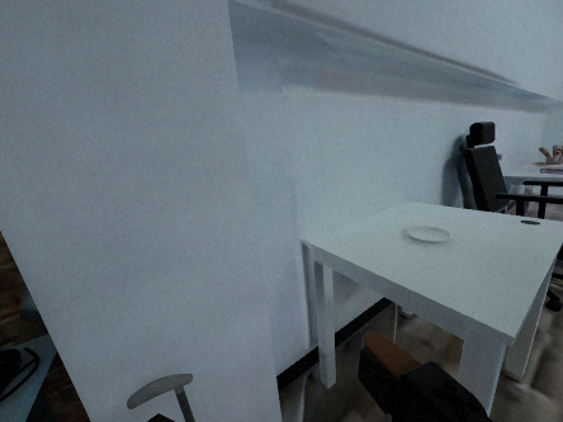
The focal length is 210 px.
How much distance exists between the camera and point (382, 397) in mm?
106

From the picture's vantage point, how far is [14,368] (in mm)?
379

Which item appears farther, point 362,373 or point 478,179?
point 478,179

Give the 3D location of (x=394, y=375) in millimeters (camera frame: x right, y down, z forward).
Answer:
(55, 81, 102)

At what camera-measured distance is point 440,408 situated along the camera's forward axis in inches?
3.26

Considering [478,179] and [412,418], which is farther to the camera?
[478,179]

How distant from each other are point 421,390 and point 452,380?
0.050ft

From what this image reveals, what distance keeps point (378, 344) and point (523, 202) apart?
71.51 inches

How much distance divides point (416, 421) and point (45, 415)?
2.584 ft

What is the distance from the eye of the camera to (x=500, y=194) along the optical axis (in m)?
1.339

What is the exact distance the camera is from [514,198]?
128.5 cm

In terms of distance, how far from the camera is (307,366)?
1071 millimetres

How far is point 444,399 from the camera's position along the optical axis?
3.39 inches

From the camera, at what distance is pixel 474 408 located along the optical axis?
82 mm

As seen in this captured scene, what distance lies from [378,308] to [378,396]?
1511 millimetres

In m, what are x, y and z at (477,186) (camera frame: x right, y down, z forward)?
(1.379, -0.154, 1.495)

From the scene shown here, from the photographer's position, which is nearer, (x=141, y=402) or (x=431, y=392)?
(x=431, y=392)
